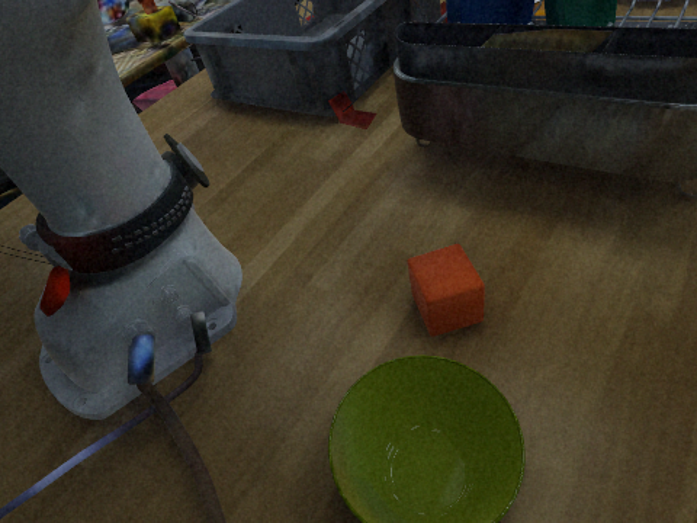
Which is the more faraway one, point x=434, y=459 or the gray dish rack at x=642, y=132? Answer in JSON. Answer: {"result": "gray dish rack at x=642, y=132"}
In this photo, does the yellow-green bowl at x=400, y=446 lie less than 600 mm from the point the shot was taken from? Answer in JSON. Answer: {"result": true}
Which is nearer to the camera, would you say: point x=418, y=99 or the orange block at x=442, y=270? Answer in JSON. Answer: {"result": "orange block at x=442, y=270"}
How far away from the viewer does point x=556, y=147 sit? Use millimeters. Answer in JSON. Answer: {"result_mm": 438}
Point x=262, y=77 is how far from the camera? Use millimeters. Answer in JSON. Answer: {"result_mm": 731}
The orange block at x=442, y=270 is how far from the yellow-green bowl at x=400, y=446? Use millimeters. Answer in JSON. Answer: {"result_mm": 143}
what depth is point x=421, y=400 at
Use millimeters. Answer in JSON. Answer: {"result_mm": 347}
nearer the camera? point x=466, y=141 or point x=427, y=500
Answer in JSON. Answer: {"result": "point x=427, y=500"}
